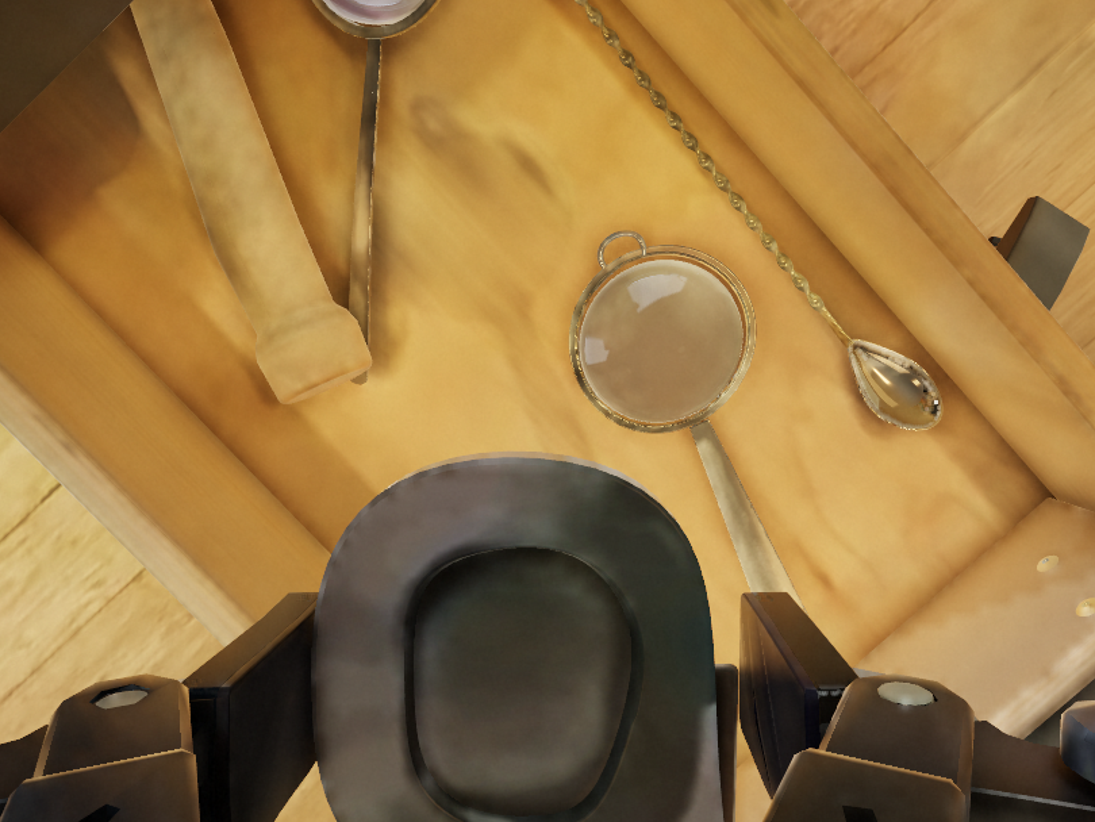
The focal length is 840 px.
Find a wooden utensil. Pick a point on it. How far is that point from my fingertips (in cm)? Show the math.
Where the fingertips would meet: at (539, 644), depth ≈ 13.1 cm
Wooden utensil: at (183, 33), depth ≈ 30.3 cm
Ahead = object depth − fingertip depth = 30.3 − 13.1 = 17.2 cm
Right of the fingertips ≈ -13.9 cm
Down from the fingertips ≈ -17.3 cm
Total distance = √(ahead² + right² + down²) = √(17.2² + (-13.9)² + (-17.3)²) = 28.1 cm
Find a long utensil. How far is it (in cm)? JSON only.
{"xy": [921, 408], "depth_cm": 34.3}
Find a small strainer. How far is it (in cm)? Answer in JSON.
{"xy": [665, 312], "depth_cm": 32.0}
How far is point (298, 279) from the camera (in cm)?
31.1
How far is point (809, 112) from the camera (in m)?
0.266
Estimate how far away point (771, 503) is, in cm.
35.2
